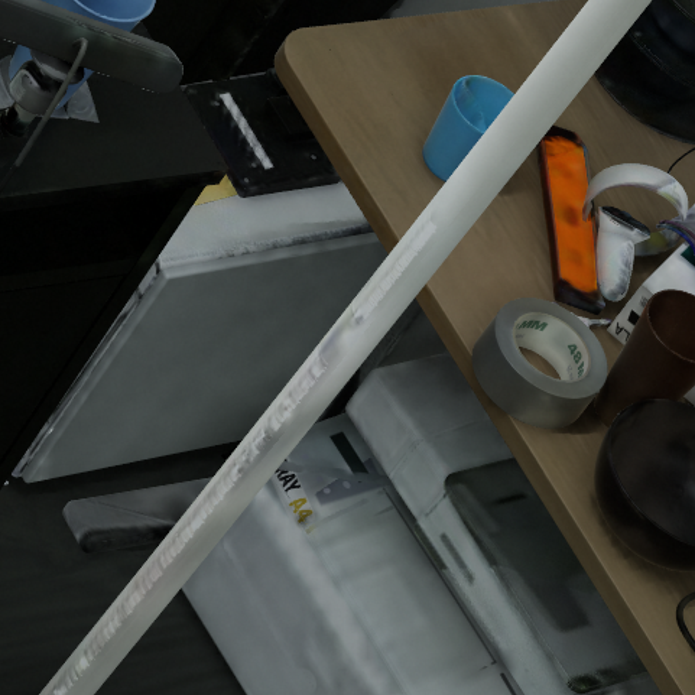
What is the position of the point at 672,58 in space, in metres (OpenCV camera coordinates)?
(0.312, -0.277, 5.080)

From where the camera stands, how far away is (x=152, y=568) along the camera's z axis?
4016 mm

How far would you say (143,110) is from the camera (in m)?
4.40

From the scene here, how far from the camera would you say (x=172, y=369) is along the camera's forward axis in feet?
17.67

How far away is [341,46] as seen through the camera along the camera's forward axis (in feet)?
16.34

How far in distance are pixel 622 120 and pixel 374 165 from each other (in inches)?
12.77

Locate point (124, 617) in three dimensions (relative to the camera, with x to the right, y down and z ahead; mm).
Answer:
(-170, 207, 4052)

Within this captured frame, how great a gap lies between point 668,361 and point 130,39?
38.75 inches

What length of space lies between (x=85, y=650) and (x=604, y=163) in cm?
113.1

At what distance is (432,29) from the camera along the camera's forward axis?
505.9 cm

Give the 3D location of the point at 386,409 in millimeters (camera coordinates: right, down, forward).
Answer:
(39, 63, 5352)

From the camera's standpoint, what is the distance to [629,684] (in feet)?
17.21

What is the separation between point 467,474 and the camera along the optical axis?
531.5 cm

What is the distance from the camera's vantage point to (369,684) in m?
5.28

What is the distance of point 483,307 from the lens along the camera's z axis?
4.83 metres
